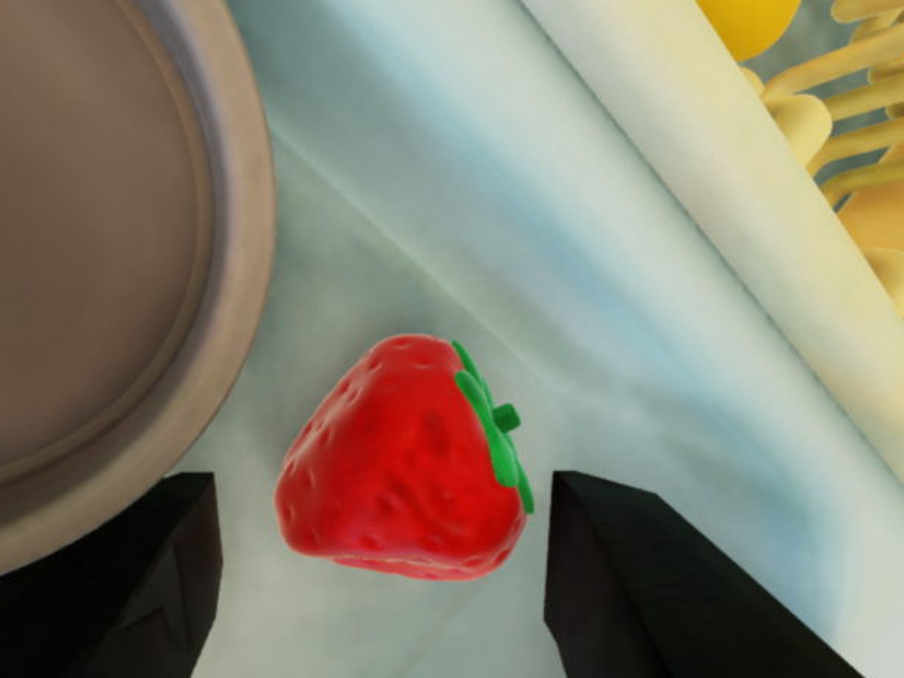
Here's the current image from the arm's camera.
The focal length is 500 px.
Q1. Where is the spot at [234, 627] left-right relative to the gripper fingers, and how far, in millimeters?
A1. 33 millimeters to the left

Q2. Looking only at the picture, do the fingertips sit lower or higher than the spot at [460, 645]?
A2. higher

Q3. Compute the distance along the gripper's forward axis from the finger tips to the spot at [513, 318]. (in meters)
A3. 0.019 meters

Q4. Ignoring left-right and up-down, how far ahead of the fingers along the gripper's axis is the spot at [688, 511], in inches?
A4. 0.4 inches

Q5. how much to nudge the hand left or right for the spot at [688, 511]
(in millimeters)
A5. 53 millimeters to the right

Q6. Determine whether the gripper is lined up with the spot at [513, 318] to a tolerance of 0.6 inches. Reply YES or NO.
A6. NO

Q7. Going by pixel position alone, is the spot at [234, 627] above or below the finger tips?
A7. below

